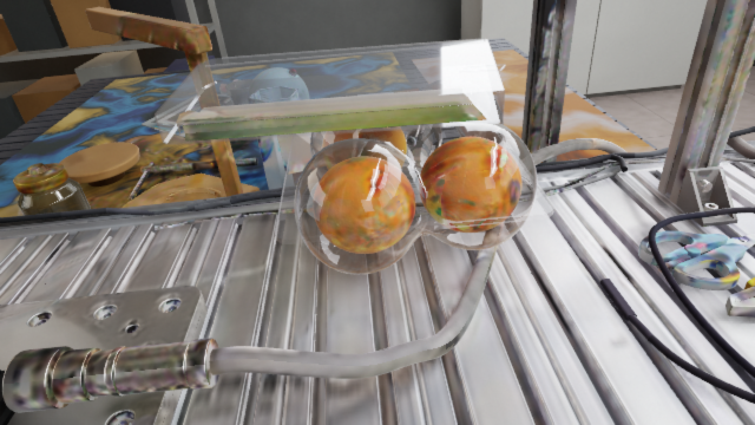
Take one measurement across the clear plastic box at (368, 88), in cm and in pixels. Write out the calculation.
Actual size ≈ 24.3 cm
Opposite edges: (165, 102), (501, 80)
Size in the image = √((501 - 165)² + (102 - 80)²) = 337 px
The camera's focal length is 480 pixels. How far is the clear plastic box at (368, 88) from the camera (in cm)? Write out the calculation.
Depth = focal length × actual size / size in the image = 480 × 24.3 / 337 = 34.6 cm
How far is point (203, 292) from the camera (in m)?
0.366
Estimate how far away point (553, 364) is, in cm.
28.7
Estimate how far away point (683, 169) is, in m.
0.400
